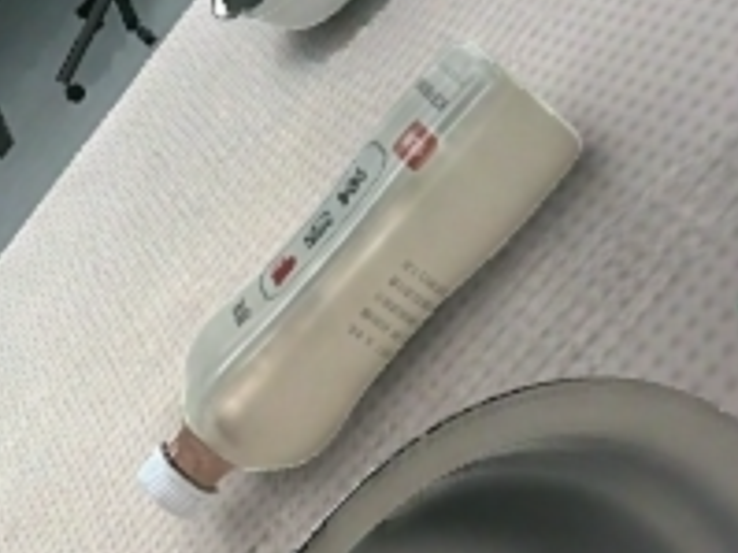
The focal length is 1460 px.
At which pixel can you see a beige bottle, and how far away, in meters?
(498, 131), 0.545 meters

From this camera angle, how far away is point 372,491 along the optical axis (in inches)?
6.62

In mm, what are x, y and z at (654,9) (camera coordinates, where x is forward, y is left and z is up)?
(594, -107, 101)

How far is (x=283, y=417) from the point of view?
0.567 metres

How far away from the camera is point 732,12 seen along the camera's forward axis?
1.813 feet

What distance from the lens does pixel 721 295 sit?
46.7 cm

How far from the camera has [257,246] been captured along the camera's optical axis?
74.9 centimetres

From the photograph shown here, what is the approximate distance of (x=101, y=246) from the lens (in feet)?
3.060

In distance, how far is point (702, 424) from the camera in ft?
0.666

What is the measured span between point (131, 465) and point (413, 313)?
213 mm

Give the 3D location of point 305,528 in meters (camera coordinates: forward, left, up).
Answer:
(0.564, 0.024, -0.098)

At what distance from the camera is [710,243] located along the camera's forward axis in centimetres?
48.6
